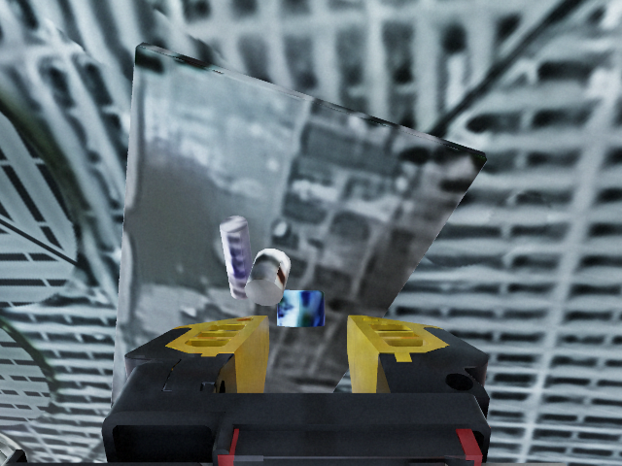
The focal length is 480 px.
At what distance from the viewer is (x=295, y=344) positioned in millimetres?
210

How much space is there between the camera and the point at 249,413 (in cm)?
8.6

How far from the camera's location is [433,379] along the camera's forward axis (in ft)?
0.338

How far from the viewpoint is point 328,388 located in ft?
0.743

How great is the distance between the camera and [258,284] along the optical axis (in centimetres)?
16.7

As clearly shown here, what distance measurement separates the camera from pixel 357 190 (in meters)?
0.156

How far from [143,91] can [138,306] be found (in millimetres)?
103

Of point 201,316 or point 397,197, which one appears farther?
point 201,316

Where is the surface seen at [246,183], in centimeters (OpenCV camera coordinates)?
(-2.2, -1.7, 16.1)

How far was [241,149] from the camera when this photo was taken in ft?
0.504

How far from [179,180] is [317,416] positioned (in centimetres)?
10.6

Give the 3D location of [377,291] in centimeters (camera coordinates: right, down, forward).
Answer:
(2.5, 2.3, 18.2)

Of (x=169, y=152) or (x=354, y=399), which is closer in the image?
(x=354, y=399)

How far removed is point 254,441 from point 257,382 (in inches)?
2.66

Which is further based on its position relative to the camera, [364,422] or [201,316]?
[201,316]

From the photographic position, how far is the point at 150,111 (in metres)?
0.151
